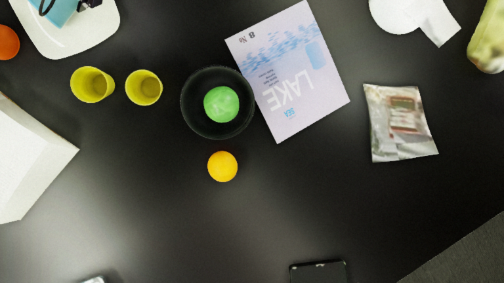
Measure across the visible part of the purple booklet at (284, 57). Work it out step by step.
Actual size: about 28.4 cm
Edges: (265, 19), (316, 121)
Size in the image = sqrt((316 - 265)^2 + (121 - 19)^2) = 114 px
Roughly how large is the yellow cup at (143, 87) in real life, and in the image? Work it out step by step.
Actual size: about 7.8 cm
Edges: (130, 74), (156, 100)
Size in the image = sqrt((156 - 130)^2 + (100 - 74)^2) = 37 px
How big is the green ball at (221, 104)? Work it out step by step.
Actual size: about 8.0 cm
Edges: (221, 86), (221, 122)
Size in the image = 122 - 86 = 36 px
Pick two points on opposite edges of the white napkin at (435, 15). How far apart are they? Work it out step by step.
Actual size: about 8.4 cm
Edges: (421, 29), (446, 6)
Size in the image = sqrt((446 - 421)^2 + (29 - 6)^2) = 34 px
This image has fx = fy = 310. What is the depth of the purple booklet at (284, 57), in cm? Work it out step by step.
Depth = focal length * actual size / size in the image = 310 * 28.4 / 114 = 77.2 cm
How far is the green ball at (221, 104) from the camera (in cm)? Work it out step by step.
Depth = focal length * actual size / size in the image = 310 * 8.0 / 36 = 68.9 cm
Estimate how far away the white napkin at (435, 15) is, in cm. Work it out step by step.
Depth = focal length * actual size / size in the image = 310 * 8.4 / 34 = 76.6 cm
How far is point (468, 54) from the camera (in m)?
0.799
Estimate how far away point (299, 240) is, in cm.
88.4
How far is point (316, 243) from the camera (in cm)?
89.1
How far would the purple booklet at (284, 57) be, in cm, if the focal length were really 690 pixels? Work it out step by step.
Depth = focal length * actual size / size in the image = 690 * 28.4 / 114 = 171.9 cm
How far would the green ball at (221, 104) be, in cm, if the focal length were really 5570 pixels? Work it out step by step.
Depth = focal length * actual size / size in the image = 5570 * 8.0 / 36 = 1237.8 cm
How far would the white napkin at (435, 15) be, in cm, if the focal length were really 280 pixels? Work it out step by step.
Depth = focal length * actual size / size in the image = 280 * 8.4 / 34 = 69.2 cm
